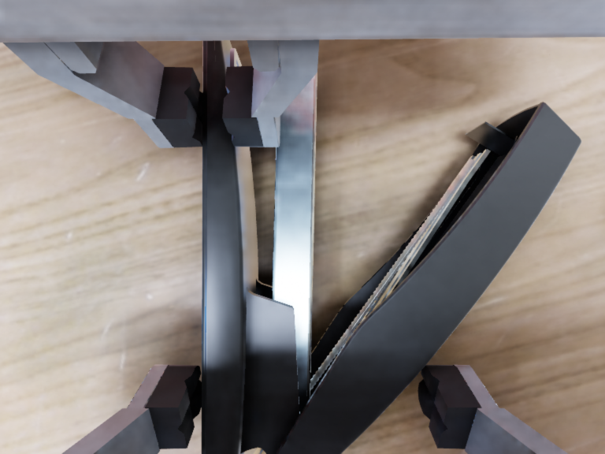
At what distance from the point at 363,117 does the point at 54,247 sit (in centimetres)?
14.9

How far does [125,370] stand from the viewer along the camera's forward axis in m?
0.13

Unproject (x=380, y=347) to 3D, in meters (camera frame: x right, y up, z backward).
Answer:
(0.025, -0.039, -0.094)

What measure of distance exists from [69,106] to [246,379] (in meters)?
0.14

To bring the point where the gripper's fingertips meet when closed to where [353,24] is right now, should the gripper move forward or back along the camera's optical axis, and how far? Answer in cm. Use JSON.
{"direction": "back", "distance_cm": 5.8}

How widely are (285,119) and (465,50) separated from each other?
0.09 m

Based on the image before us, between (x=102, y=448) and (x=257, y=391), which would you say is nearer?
(x=102, y=448)

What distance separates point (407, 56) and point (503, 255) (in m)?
0.10

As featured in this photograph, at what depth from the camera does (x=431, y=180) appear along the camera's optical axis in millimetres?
129

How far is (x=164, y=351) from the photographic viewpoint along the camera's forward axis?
5.06 inches

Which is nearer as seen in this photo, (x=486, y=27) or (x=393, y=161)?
(x=486, y=27)

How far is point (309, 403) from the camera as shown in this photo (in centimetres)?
9.4

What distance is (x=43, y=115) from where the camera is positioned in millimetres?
132

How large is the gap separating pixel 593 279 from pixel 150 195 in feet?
0.65

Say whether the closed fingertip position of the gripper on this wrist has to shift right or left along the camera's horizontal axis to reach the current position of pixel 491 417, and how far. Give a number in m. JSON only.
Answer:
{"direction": "right", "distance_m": 0.048}

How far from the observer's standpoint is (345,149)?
13.0 centimetres

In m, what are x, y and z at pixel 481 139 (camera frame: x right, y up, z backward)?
(0.070, 0.034, -0.114)

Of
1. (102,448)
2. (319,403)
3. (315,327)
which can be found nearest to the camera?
(102,448)

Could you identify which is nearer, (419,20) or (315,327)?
(419,20)

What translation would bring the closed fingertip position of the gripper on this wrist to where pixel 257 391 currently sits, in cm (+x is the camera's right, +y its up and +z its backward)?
(-1.8, -0.2, 0.6)

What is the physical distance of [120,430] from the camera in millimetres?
76

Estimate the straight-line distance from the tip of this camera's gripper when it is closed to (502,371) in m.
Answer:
0.09

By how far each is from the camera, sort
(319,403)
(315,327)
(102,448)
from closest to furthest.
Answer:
(102,448) → (319,403) → (315,327)

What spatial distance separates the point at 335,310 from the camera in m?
0.13

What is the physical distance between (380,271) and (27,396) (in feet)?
0.54

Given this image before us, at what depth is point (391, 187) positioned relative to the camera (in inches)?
5.10

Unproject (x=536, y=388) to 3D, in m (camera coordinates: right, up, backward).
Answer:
(0.101, -0.070, -0.126)
